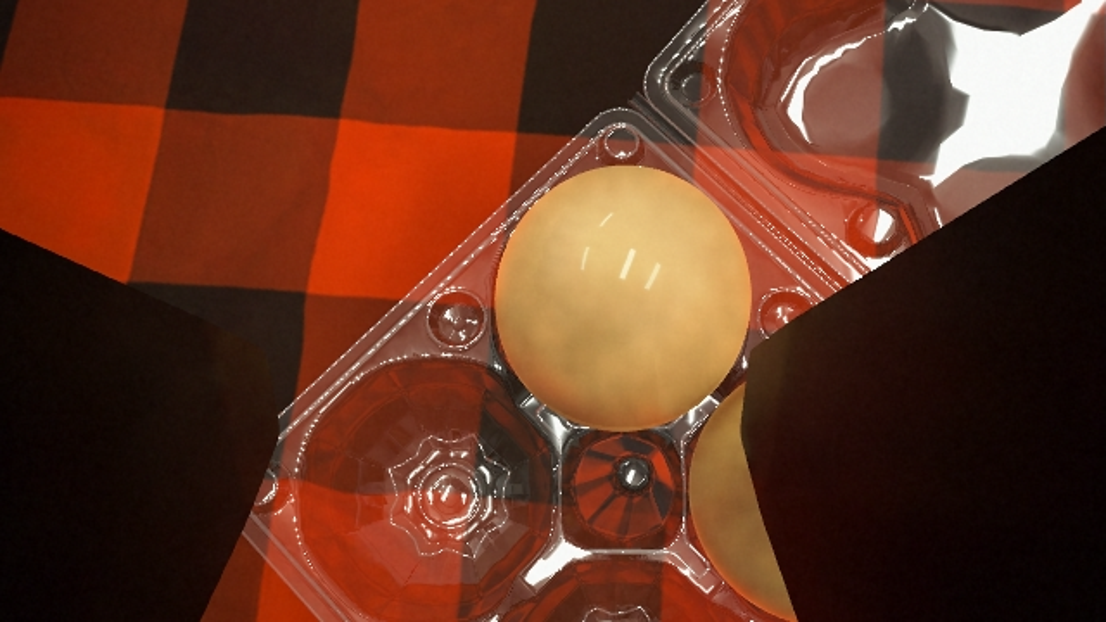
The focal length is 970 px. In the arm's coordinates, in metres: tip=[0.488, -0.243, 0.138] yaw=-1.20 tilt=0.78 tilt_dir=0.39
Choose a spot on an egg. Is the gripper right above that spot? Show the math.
Egg: at (638, 244)
Going straight down, the gripper lands at: (538, 453)
Error right in the picture ≈ 0.017 m
Error up in the picture ≈ 0.024 m
Picture right, in the arm's axes = (cos(yaw), sin(yaw)) = (cos(-1.20), sin(-1.20)) = (0.362, -0.932)
Picture up, in the arm's axes = (-sin(yaw), cos(yaw)) = (0.932, 0.362)
Move = error right · picture right + error up · picture up = 0.017 · (0.362, -0.932) + 0.024 · (0.932, 0.362) = (0.029, -0.007) m
Goal = tip + move = (0.488, -0.243) + (0.029, -0.007) = (0.517, -0.250) m
Distance to move = √(0.029² + (-0.007)²) = 0.030 m
Lined up (within 0.02 m)? 0.030 ≥ 0.02, so no
